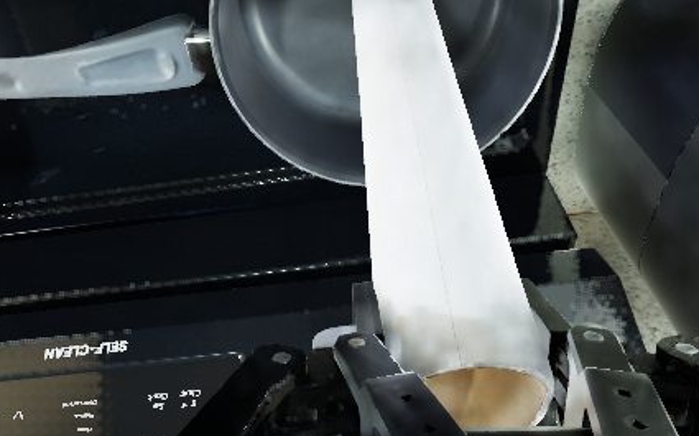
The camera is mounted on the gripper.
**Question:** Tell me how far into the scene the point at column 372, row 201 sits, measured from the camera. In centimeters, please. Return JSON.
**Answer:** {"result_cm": 18.1}

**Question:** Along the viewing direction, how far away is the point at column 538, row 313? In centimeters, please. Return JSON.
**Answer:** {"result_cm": 14.0}

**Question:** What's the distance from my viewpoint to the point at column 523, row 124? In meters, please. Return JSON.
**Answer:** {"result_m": 0.437}

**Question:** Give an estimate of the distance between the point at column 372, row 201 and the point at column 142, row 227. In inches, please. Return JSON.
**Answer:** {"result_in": 14.3}

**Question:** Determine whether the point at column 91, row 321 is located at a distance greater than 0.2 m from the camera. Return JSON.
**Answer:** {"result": true}

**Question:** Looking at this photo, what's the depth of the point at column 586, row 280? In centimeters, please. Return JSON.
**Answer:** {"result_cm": 34.0}

